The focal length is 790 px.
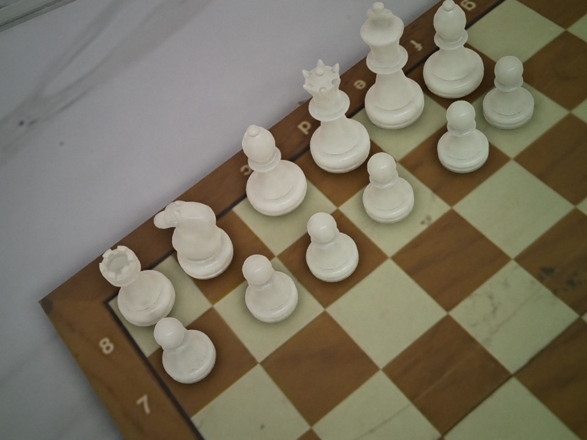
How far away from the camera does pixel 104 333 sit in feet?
0.819

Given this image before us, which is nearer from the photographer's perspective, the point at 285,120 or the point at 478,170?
the point at 478,170

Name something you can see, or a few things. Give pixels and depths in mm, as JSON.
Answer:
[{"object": "white rook", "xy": [151, 295], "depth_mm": 243}, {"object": "white pawn", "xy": [195, 350], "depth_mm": 230}]

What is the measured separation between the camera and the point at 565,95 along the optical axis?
260 millimetres

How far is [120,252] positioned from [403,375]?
89 mm

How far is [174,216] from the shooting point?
0.762ft

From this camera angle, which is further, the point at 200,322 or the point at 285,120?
the point at 285,120

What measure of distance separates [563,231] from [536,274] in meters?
0.016

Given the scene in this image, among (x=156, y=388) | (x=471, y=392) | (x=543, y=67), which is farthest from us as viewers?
(x=543, y=67)

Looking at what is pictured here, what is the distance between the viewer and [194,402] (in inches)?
9.09

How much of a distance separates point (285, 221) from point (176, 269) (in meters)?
0.039

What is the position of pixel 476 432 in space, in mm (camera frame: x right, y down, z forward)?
(48, 56, 210)

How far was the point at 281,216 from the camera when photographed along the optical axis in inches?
10.19

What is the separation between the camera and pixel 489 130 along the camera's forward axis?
259 mm

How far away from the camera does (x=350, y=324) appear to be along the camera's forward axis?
9.19 inches

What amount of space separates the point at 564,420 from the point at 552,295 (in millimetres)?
36

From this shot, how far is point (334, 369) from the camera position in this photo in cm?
22.7

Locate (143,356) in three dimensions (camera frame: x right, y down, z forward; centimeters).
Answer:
(-4.6, 4.2, 24.2)
